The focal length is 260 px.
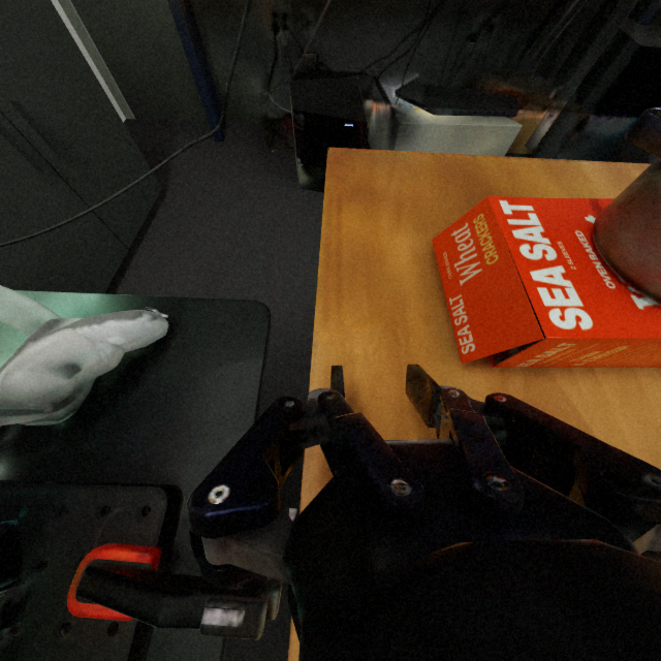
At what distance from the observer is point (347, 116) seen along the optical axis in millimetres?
1161

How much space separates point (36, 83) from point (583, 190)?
1.460 metres

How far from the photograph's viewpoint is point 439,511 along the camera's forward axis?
67 millimetres

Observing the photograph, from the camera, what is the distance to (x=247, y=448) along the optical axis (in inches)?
3.38

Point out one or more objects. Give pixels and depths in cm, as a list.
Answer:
- red cracker box (525, 279): 18.3 cm

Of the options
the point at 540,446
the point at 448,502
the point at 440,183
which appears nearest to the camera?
the point at 448,502

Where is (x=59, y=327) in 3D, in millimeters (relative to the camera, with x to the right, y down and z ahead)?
(-184, -2, 175)

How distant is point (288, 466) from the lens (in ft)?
0.355

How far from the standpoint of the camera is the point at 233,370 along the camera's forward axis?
0.690ft

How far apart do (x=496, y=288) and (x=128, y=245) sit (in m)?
1.519

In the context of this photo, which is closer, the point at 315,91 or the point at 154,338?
the point at 154,338

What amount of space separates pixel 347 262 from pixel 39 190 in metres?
1.185

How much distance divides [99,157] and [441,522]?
155.1 centimetres

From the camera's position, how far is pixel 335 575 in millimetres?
53

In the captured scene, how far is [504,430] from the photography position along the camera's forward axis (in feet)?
0.400

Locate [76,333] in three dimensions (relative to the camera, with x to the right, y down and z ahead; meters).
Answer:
(-0.169, 0.002, 0.172)

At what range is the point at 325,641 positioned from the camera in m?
0.040

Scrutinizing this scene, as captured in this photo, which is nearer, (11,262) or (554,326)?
(554,326)
